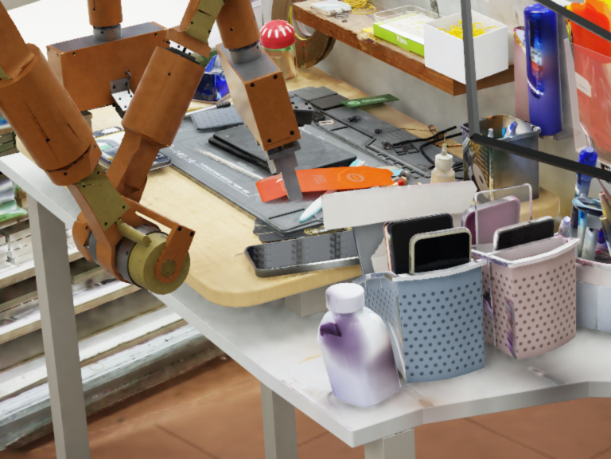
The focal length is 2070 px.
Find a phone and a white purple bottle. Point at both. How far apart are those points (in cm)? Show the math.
Phone: pixel (428, 254), depth: about 219.8 cm
White purple bottle: pixel (371, 373), depth: about 220.0 cm
Gap across the image: about 14.0 cm
Depth gap = 220.0 - 219.8 = 0.2 cm
Straight-line distance = sqrt(gap across the image^2 + depth gap^2) = sqrt(14.0^2 + 0.2^2) = 14.0 cm
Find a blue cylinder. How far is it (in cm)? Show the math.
Location: (546, 92)
Opposite edges: (526, 70), (560, 68)
Span in the image = sqrt((560 - 526)^2 + (70 - 68)^2) = 34 px
Actual span: about 4.0 cm
Depth = focal length * actual span / span in the image = 2070 * 4.0 / 34 = 243.5 cm
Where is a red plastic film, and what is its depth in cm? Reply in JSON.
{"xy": [379, 177], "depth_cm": 258.5}
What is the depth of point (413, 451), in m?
2.207
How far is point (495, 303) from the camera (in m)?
2.292
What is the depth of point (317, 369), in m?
2.295
